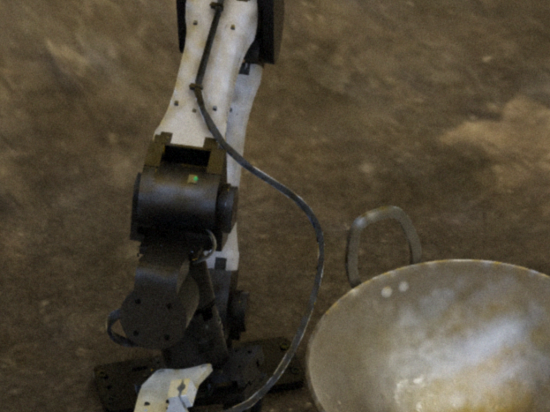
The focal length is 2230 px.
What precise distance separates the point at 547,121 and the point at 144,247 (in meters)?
0.830

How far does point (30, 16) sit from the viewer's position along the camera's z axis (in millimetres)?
2721

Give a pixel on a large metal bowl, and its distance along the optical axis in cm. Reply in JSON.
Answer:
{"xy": [542, 377], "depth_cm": 213.5}

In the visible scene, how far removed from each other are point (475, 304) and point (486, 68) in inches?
22.49

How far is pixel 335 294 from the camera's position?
230.8 centimetres

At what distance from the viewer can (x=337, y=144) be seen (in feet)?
8.293

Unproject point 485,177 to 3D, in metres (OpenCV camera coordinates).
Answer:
(0.235, -0.032, 2.486)

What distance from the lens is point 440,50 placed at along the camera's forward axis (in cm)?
269.7

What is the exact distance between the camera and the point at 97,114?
8.388 ft

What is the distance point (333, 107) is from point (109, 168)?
0.285m

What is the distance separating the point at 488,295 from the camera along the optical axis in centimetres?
216.0

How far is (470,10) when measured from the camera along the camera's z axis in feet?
9.109

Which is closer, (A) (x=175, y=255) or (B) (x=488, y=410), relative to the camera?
(A) (x=175, y=255)

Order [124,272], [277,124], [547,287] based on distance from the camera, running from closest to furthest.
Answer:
[547,287] → [124,272] → [277,124]

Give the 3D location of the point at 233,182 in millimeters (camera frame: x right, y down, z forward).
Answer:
(-39, -22, 2082)

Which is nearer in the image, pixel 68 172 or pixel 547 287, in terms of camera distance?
pixel 547 287

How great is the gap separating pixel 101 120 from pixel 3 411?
504 millimetres

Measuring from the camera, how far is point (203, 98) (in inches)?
76.29
